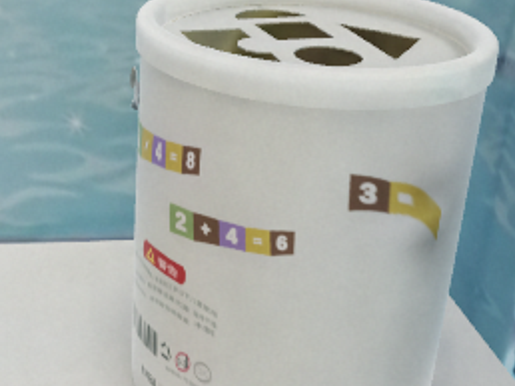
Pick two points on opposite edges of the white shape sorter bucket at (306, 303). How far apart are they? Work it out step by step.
Actual span ≈ 16.2 cm
Edges: (133, 262), (448, 289)
Span in the image = √((448 - 133)² + (289 - 262)²) = 316 px
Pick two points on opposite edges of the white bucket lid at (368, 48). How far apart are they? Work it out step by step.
Actual span ≈ 16.6 cm
Edges: (135, 32), (496, 57)
Span in the image = √((496 - 135)² + (57 - 32)²) = 362 px
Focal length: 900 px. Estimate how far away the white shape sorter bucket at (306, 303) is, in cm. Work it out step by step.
Depth = focal length × actual span / span in the image = 900 × 16.2 / 316 = 46.1 cm
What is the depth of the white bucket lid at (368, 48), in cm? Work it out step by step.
Depth = focal length × actual span / span in the image = 900 × 16.6 / 362 = 41.3 cm
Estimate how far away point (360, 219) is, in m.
0.41
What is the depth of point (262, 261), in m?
0.42
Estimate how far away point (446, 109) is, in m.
0.40
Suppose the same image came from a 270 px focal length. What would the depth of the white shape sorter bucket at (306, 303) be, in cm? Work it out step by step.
Depth = focal length × actual span / span in the image = 270 × 16.2 / 316 = 13.8 cm
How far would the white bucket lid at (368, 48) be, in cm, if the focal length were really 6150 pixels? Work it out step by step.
Depth = focal length × actual span / span in the image = 6150 × 16.6 / 362 = 282.0 cm
